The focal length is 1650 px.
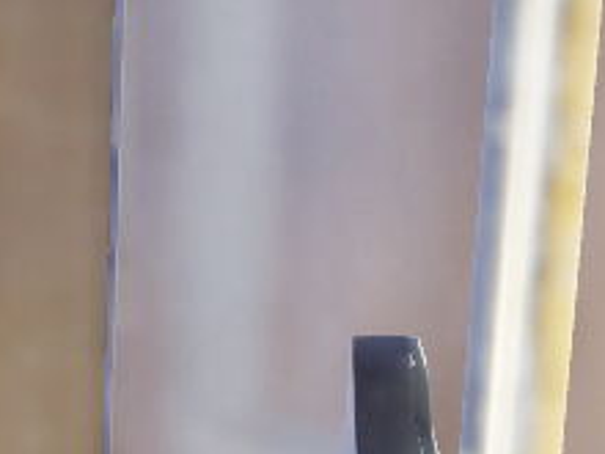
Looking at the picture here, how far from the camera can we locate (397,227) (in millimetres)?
227

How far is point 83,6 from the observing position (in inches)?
7.39

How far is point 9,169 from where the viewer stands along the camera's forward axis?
0.185 meters

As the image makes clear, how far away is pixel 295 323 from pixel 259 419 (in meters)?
0.013

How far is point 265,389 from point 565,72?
0.191ft

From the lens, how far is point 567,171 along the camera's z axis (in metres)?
0.194

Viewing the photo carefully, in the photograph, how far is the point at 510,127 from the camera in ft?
0.633

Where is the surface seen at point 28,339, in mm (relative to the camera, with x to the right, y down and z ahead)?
(-32, 13, 191)

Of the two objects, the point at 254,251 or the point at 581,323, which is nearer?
the point at 254,251

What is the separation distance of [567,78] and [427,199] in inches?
1.72

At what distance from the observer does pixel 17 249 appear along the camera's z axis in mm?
187

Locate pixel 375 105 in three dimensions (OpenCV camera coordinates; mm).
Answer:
(10, -16, 220)

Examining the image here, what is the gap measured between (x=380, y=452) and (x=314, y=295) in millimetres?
78

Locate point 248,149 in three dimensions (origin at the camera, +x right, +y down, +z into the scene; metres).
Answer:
(-0.007, -0.010, 0.206)

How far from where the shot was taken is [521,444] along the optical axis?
199 millimetres

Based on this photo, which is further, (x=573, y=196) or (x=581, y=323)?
(x=581, y=323)

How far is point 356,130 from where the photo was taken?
0.218 metres

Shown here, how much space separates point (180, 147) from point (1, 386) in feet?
0.117

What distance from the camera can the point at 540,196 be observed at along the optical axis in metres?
0.193
